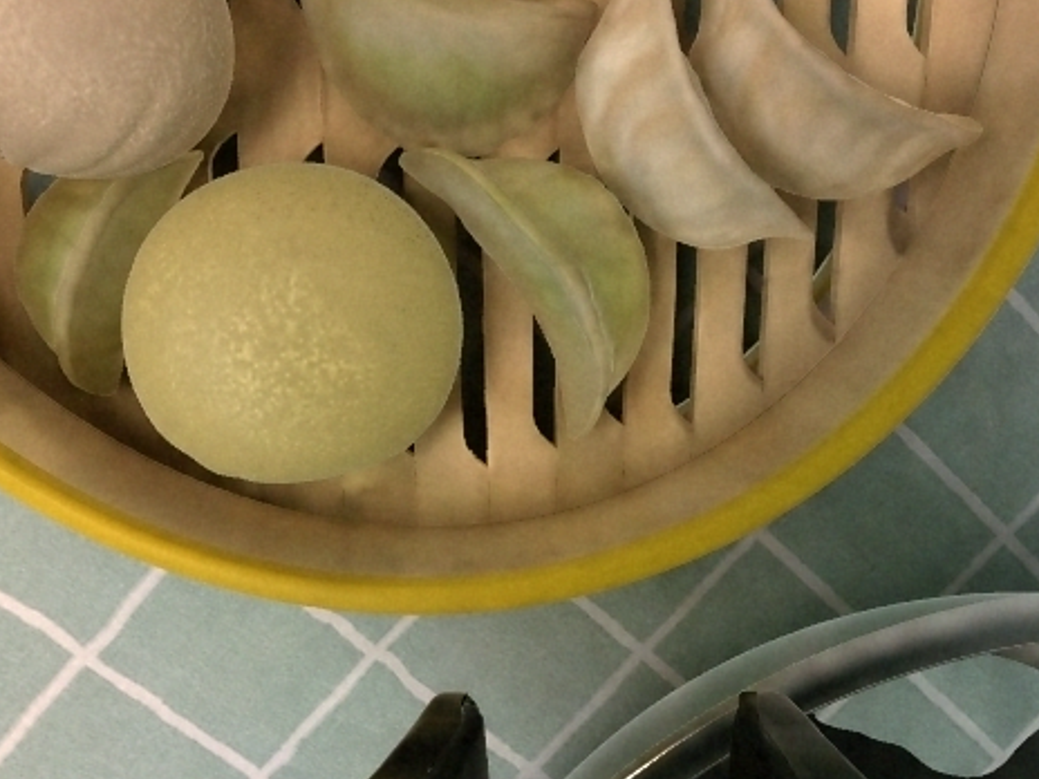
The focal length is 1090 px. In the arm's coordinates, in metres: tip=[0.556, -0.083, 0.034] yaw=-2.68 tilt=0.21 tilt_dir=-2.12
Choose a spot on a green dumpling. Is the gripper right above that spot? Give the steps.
Green dumpling: at (545, 202)
Spot straight below the gripper: (547, 578)
Error right in the image ≈ 0.003 m
Error up in the image ≈ 0.059 m
Image right, in the arm's axes = (cos(yaw), sin(yaw)) = (cos(-2.68), sin(-2.68)) = (-0.895, -0.445)
Image up, in the arm's axes = (-sin(yaw), cos(yaw)) = (0.445, -0.895)
Move = error right × image right + error up × image up = 0.003 × (-0.895, -0.445) + 0.059 × (0.445, -0.895) = (0.024, -0.054) m
Target = tip + move = (0.556, -0.083) + (0.024, -0.054) = (0.580, -0.137) m
Length of the move = √(0.024² + (-0.054)²) = 0.059 m
Lined up (within 0.02 m)? 0.059 ≥ 0.02, so no
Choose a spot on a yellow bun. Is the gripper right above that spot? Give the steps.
Yellow bun: at (278, 339)
Spot straight below the gripper: (547, 578)
Error right in the image ≈ -0.039 m
Error up in the image ≈ 0.040 m
Image right, in the arm's axes = (cos(yaw), sin(yaw)) = (cos(-2.68), sin(-2.68)) = (-0.895, -0.445)
Image up, in the arm's axes = (-sin(yaw), cos(yaw)) = (0.445, -0.895)
Move = error right × image right + error up × image up = -0.039 × (-0.895, -0.445) + 0.040 × (0.445, -0.895) = (0.053, -0.018) m
Target = tip + move = (0.556, -0.083) + (0.053, -0.018) = (0.609, -0.101) m
Length of the move = √(0.053² + (-0.018)²) = 0.056 m
Lined up (within 0.02 m)? 0.056 ≥ 0.02, so no
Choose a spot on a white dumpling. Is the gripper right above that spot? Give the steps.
White dumpling: at (704, 207)
Spot straight below the gripper: (547, 578)
Error right in the image ≈ 0.030 m
Error up in the image ≈ 0.058 m
Image right, in the arm's axes = (cos(yaw), sin(yaw)) = (cos(-2.68), sin(-2.68)) = (-0.895, -0.445)
Image up, in the arm's axes = (-sin(yaw), cos(yaw)) = (0.445, -0.895)
Move = error right × image right + error up × image up = 0.030 × (-0.895, -0.445) + 0.058 × (0.445, -0.895) = (-0.001, -0.065) m
Target = tip + move = (0.556, -0.083) + (-0.001, -0.065) = (0.555, -0.148) m
Length of the move = √((-0.001)² + (-0.065)²) = 0.065 m
Lined up (within 0.02 m)? 0.065 ≥ 0.02, so no
